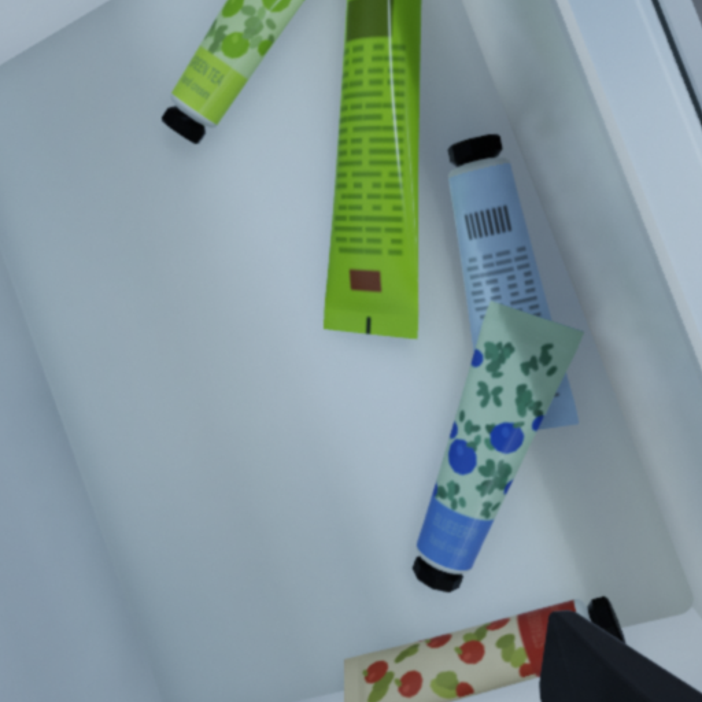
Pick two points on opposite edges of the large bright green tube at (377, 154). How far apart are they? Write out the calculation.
Actual size ≈ 3.3 cm
Edges: (337, 154), (417, 155)
Size in the image = sqrt((417 - 337)^2 + (155 - 154)^2) = 80 px
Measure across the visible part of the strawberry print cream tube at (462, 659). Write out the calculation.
Actual size ≈ 2.6 cm
Edges: (455, 630), (472, 696)
Size in the image = sqrt((472 - 455)^2 + (696 - 630)^2) = 68 px
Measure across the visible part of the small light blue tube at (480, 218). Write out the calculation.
Actual size ≈ 5.6 cm
Edges: (466, 163), (504, 305)
Size in the image = sqrt((504 - 466)^2 + (305 - 163)^2) = 147 px
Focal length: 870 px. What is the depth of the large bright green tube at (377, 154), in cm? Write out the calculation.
Distance = focal length * actual size / size in the image = 870 * 3.3 / 80 = 35.9 cm
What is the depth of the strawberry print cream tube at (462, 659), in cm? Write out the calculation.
Distance = focal length * actual size / size in the image = 870 * 2.6 / 68 = 33.3 cm
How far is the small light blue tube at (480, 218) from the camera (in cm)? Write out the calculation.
Distance = focal length * actual size / size in the image = 870 * 5.6 / 147 = 33.1 cm
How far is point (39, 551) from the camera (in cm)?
39.0
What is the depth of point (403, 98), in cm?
33.6
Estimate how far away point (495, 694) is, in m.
0.340
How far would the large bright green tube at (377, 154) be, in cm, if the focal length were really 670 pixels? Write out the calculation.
Distance = focal length * actual size / size in the image = 670 * 3.3 / 80 = 27.6 cm
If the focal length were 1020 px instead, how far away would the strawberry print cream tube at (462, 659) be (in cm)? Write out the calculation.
Distance = focal length * actual size / size in the image = 1020 * 2.6 / 68 = 39.0 cm
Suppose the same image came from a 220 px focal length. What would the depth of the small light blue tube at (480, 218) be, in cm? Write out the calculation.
Distance = focal length * actual size / size in the image = 220 * 5.6 / 147 = 8.4 cm
